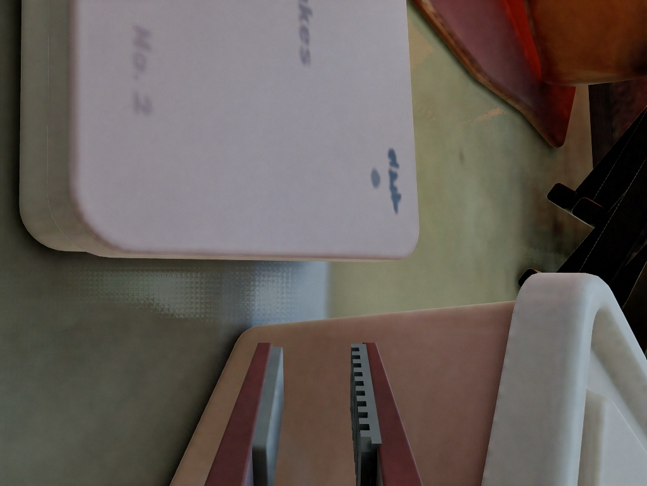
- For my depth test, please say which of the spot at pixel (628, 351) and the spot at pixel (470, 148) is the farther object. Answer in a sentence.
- The spot at pixel (470, 148) lies farther out.
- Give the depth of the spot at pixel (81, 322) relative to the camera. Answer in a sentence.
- I'd estimate 0.222 m.
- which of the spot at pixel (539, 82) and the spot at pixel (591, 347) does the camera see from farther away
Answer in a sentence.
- That would be the spot at pixel (539, 82).
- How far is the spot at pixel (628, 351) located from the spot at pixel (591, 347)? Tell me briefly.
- Approximately 0.016 m.
